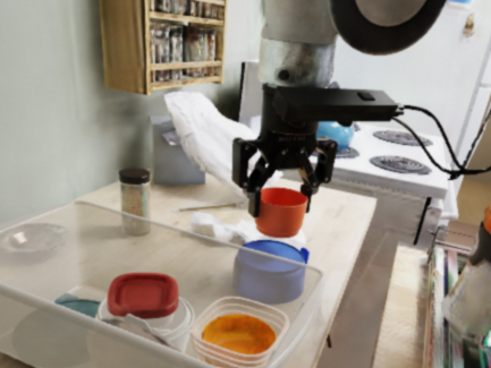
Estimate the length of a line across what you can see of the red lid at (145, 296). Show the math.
True size ≈ 6.5 cm
Opposite edges: (107, 296), (179, 296)
Size in the image = 179 - 107 = 72 px
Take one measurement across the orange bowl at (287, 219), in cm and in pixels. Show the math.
True size ≈ 6.2 cm
Opposite edges: (259, 208), (303, 218)
Size in the image = √((303 - 259)² + (218 - 208)²) = 45 px
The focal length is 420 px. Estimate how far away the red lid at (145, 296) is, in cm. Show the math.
Distance = focal length × true size / size in the image = 420 × 6.5 / 72 = 37.9 cm
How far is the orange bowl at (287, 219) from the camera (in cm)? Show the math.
Distance = focal length × true size / size in the image = 420 × 6.2 / 45 = 57.9 cm
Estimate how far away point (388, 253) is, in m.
1.277
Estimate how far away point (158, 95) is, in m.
1.015
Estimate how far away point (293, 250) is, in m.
0.627
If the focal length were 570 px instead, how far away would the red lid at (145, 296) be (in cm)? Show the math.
Distance = focal length × true size / size in the image = 570 × 6.5 / 72 = 51.5 cm
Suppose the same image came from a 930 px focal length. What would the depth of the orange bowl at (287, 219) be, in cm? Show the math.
Distance = focal length × true size / size in the image = 930 × 6.2 / 45 = 128.1 cm
